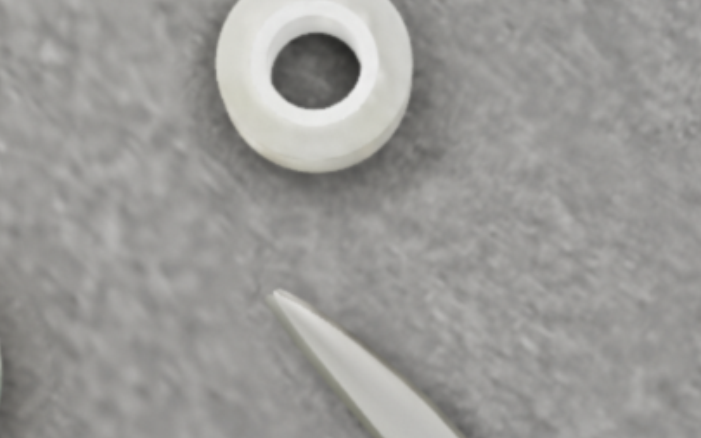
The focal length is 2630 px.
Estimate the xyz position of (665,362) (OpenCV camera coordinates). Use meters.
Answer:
(0.087, 0.040, 0.727)

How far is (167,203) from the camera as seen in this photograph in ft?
2.404

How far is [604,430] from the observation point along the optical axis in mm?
725

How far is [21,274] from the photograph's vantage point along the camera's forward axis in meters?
0.731

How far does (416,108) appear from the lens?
0.735m

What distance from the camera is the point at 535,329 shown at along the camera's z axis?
72.8cm

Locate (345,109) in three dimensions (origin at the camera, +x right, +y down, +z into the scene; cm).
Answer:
(-0.1, -2.9, 70.7)

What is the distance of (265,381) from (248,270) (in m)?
0.031

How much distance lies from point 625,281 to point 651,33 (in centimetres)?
7.0

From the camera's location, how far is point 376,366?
723mm

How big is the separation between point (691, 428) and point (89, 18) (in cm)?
20.3

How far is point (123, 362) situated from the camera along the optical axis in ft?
2.390

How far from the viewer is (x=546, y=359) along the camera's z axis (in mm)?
727

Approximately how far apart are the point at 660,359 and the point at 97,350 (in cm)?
15.5
